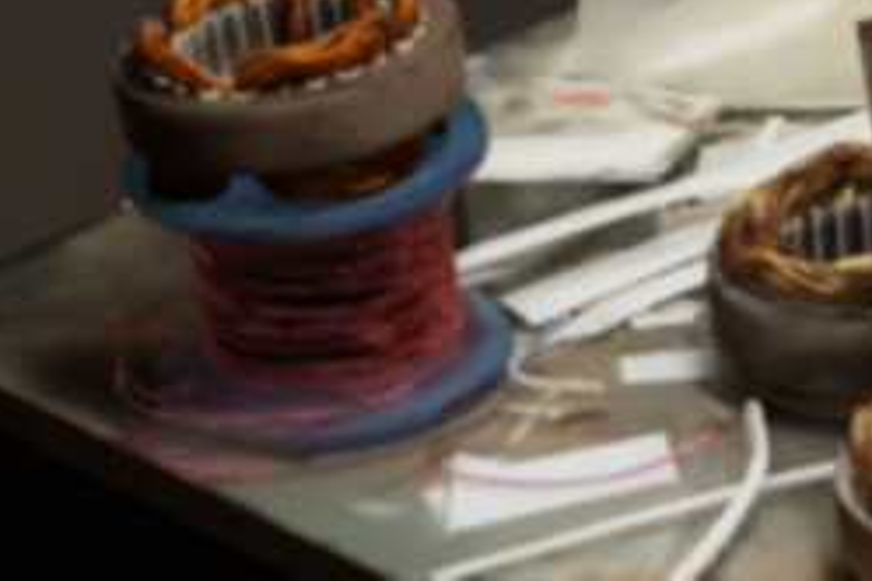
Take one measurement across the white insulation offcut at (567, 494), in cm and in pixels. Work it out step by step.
Physical span ≈ 7.4 cm
Edge pixels: (448, 504), (644, 488)
Apparent span = √((644 - 448)² + (504 - 488)²) = 197 px
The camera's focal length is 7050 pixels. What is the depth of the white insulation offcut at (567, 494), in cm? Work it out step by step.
Depth = focal length × physical span / apparent span = 7050 × 7.4 / 197 = 264.8 cm
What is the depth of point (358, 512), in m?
2.644
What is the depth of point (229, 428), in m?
2.699
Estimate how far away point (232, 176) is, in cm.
264.9
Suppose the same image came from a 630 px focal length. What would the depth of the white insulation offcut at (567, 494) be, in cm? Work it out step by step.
Depth = focal length × physical span / apparent span = 630 × 7.4 / 197 = 23.7 cm
